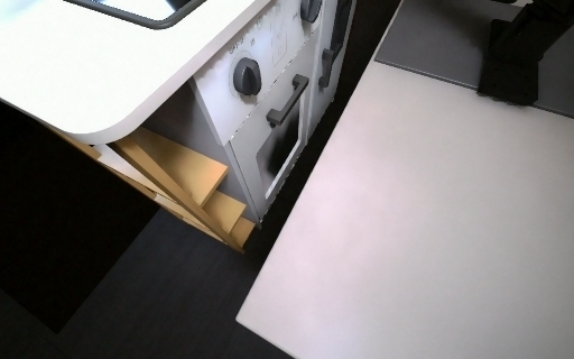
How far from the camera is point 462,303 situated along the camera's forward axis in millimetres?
204

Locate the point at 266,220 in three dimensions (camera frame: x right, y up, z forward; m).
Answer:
(-0.064, -0.127, 0.685)

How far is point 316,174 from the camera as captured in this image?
0.27 m

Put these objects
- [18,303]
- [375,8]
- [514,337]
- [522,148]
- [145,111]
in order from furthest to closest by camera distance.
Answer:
1. [375,8]
2. [18,303]
3. [522,148]
4. [514,337]
5. [145,111]

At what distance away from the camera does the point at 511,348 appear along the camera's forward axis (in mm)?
188

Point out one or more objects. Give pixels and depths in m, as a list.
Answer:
- oven knob (311, 9): 0.331 m
- oven door (268, 165): 0.521 m

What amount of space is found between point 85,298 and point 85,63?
693 millimetres

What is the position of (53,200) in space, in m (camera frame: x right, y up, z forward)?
(-0.758, -0.067, 0.716)

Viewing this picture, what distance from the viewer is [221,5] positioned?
0.695ft

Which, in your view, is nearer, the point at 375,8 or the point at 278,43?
the point at 278,43

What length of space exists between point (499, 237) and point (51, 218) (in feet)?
3.49

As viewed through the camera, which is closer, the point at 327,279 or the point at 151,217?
the point at 327,279

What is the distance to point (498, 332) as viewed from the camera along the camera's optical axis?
19.3 cm

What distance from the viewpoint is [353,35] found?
1.13 metres

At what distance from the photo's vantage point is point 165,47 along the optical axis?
0.18 m

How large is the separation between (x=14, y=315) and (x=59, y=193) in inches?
13.62

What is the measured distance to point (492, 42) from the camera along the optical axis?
351 millimetres

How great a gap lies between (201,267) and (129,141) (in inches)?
21.17
